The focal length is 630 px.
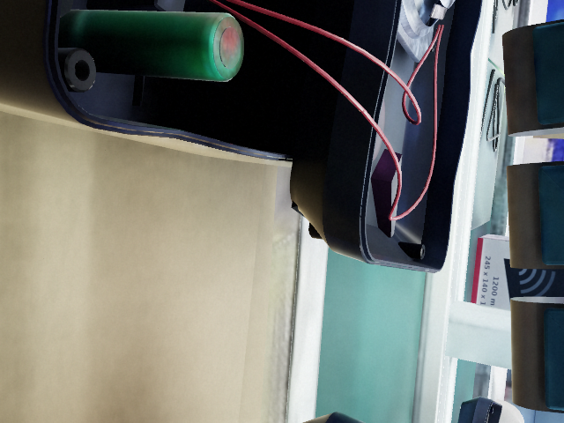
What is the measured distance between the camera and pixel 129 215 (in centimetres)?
28.6

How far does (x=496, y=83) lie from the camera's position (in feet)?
3.842

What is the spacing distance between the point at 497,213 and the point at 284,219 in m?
1.044

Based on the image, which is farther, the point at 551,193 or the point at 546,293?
the point at 546,293

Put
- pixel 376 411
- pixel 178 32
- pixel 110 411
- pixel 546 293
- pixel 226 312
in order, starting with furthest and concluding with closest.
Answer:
pixel 546 293
pixel 376 411
pixel 226 312
pixel 110 411
pixel 178 32

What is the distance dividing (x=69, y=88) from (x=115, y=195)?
0.142 metres

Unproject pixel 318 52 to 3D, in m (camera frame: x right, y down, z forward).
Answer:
(0.013, -0.057, 0.228)

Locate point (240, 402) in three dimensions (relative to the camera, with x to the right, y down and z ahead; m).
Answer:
(-0.027, 0.121, 0.401)

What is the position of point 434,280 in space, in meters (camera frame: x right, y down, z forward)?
(0.206, 0.094, 0.857)

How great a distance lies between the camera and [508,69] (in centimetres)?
15.0

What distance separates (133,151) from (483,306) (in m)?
0.719

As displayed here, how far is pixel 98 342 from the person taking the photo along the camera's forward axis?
0.276 meters

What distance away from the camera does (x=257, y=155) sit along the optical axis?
0.206m

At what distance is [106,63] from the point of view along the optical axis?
198 millimetres

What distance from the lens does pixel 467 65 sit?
0.345 m

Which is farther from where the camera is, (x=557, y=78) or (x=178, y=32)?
(x=178, y=32)

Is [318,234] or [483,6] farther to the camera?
[483,6]

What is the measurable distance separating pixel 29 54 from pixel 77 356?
16.8cm

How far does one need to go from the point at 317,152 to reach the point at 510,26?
3.839 feet

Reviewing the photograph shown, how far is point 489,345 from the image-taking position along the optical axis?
2.819 feet

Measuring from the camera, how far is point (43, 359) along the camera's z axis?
0.249 meters

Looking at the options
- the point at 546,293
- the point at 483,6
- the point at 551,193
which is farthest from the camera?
the point at 546,293

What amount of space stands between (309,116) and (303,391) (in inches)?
10.62
